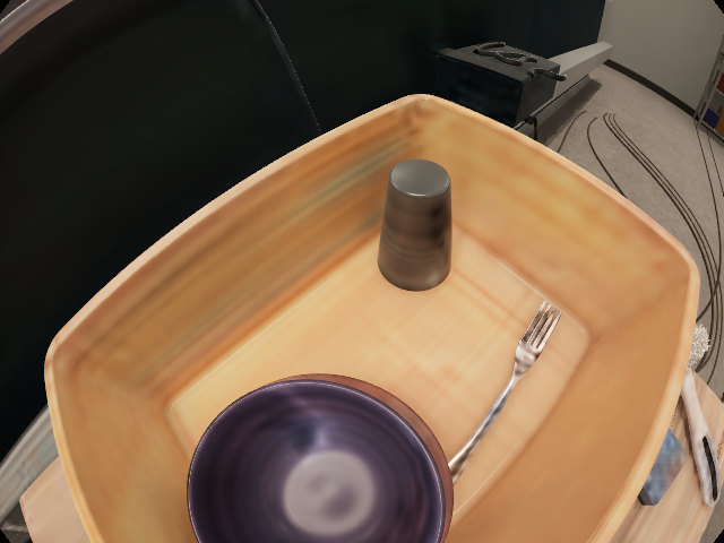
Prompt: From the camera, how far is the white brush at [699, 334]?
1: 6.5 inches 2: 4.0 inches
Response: 1

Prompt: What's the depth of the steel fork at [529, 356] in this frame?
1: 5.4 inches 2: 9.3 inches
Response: 2

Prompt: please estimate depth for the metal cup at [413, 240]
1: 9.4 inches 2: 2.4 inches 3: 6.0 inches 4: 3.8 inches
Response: 1

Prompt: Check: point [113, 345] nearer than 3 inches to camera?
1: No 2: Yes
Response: 1

